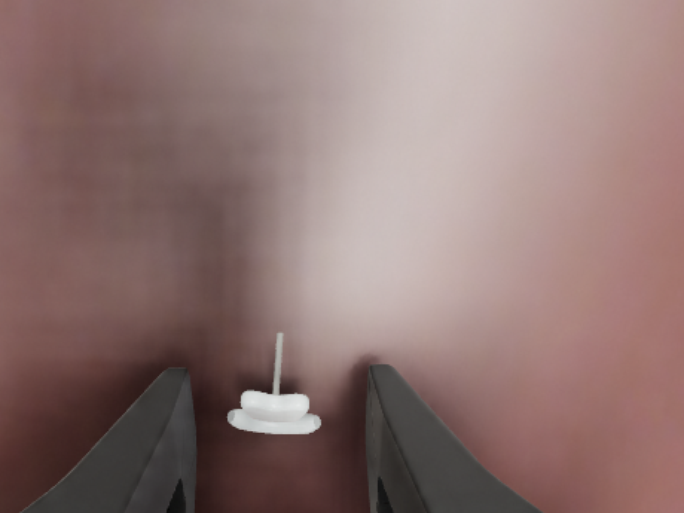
Which is the more faraway one, the spot at pixel (115, 506) or the spot at pixel (608, 222)?

spot at pixel (608, 222)

How far does the spot at pixel (210, 43) lie from the point of view of this shot in inches? No need to be exact. Digits only.

4

Estimate the distance between the camera and the white earring near (255, 409). I need it in inches. No need to be exact. Digits only.

4

how far away is the spot at pixel (629, 199) from the camera in this shot
I need it in inches. No need to be exact. Digits only.

5

How far is the spot at pixel (608, 222) located from the white earring near (255, 409) in inches? No need to be exact. Digits only.

2

Could you estimate how far the spot at pixel (6, 60) is from the camera in inches? No need to be exact. Digits only.

4

From where this photo was taken, how far away is the spot at pixel (625, 238) in inches? No need to be exact. Digits only.

5

is the camera less than 2.6 inches away from the spot at pixel (604, 492)
Write 1 for yes and 0 for no.

0

